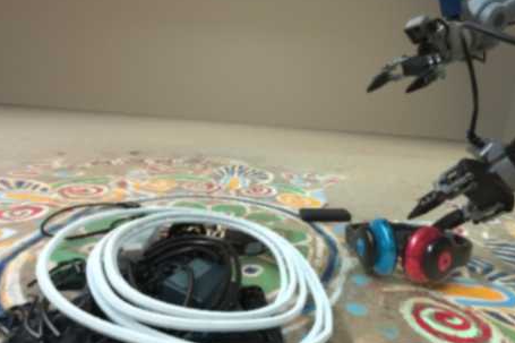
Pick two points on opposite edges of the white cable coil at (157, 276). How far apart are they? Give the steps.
Actual size ≈ 23.3 cm
Opposite edges: (39, 256), (330, 306)
Size in pixels = √((330 − 39)² + (306 − 256)²) = 295 px
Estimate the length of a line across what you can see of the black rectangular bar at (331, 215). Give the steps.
Actual size ≈ 10.3 cm
Opposite edges: (299, 215), (351, 215)
Size in pixels = 351 − 299 = 52 px
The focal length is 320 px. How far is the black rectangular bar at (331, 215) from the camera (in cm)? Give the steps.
Depth = focal length × actual size / size in pixels = 320 × 10.3 / 52 = 63.4 cm
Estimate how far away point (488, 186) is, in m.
0.399
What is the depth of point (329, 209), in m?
0.630
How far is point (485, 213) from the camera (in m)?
0.421
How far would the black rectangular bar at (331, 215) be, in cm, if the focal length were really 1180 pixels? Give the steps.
Depth = focal length × actual size / size in pixels = 1180 × 10.3 / 52 = 233.7 cm
